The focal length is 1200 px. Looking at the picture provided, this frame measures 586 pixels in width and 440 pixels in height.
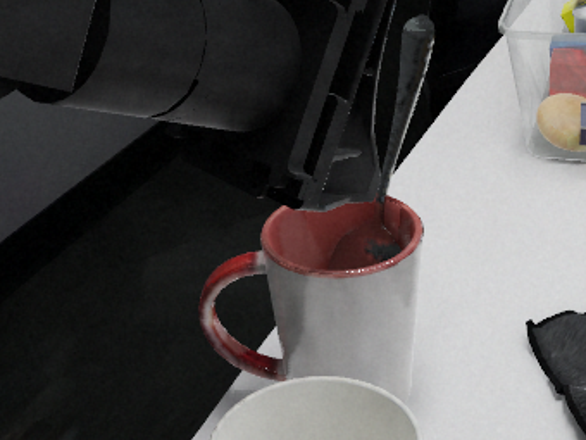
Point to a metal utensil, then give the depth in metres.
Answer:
(380, 244), 0.674 metres

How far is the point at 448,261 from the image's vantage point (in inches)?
31.83

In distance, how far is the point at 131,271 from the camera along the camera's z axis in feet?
7.350

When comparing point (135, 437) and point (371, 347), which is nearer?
point (371, 347)

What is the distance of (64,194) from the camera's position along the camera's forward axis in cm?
229.5

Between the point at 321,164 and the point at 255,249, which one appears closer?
the point at 321,164

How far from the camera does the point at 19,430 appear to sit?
187.1 cm

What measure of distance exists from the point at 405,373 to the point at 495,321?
0.332ft

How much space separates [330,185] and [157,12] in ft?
0.490

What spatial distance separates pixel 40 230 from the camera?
2244mm

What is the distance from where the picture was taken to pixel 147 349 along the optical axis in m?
2.026

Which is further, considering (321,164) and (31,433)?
(31,433)

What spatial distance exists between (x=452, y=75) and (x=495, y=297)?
3.031 ft

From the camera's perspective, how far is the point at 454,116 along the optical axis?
99.3 centimetres

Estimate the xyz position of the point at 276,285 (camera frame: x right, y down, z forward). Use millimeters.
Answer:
(-9, 34, 638)

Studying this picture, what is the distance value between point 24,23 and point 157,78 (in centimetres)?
7.1

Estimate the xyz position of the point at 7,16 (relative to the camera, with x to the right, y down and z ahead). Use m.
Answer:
(-0.084, -0.060, 0.355)

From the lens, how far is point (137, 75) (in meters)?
0.414
